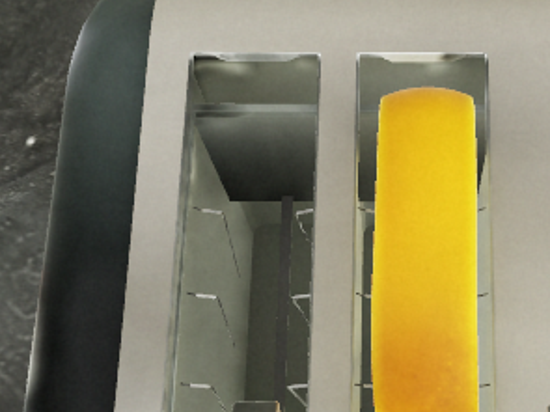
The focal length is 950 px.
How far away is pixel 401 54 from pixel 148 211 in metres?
0.083

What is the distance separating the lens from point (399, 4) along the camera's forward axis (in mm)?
280

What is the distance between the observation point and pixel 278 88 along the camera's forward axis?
30.4 cm

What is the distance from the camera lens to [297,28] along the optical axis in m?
0.279

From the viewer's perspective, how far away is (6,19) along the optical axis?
520mm

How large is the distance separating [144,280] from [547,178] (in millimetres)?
111

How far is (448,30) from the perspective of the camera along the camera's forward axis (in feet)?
0.895

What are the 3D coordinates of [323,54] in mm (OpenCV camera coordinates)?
(14, -43, 275)

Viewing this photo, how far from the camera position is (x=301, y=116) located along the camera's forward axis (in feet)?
0.938

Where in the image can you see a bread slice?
[422,204]

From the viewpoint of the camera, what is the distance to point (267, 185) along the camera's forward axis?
0.340 metres

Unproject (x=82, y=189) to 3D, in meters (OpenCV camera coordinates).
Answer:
(-0.052, -0.004, 0.272)

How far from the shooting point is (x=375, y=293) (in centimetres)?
18.9

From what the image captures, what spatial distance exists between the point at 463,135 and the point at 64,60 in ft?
1.131
